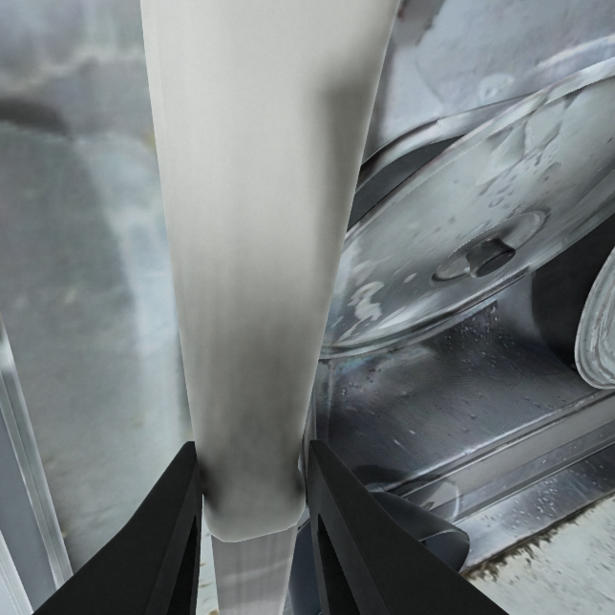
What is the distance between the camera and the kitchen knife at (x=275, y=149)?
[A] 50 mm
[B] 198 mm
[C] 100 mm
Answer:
A
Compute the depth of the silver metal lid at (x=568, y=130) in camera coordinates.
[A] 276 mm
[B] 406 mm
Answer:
A
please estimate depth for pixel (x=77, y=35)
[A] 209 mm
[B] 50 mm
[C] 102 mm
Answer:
C
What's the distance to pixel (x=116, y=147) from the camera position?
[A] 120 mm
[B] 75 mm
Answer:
A
